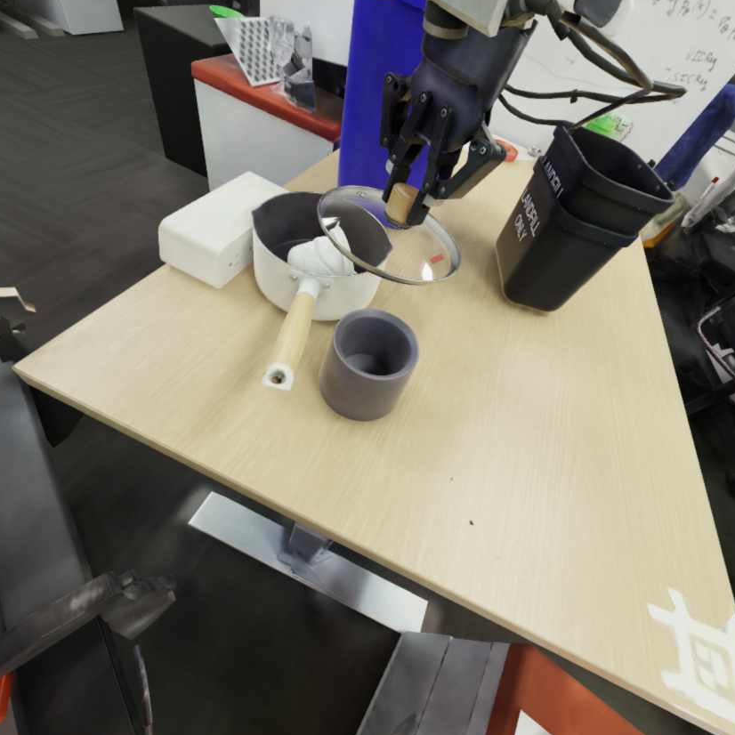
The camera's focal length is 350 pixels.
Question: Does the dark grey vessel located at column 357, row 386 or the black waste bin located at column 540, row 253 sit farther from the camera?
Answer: The black waste bin

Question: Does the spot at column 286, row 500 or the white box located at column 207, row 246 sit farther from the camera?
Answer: The white box located at column 207, row 246

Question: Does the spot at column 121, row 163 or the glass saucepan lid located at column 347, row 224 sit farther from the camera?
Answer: The spot at column 121, row 163

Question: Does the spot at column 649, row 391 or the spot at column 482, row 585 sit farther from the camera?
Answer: The spot at column 649, row 391

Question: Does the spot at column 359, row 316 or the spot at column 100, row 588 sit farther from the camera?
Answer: The spot at column 359, row 316

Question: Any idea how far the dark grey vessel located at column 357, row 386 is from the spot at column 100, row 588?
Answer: About 21.5 cm

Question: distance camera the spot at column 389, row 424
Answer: About 37.7 cm

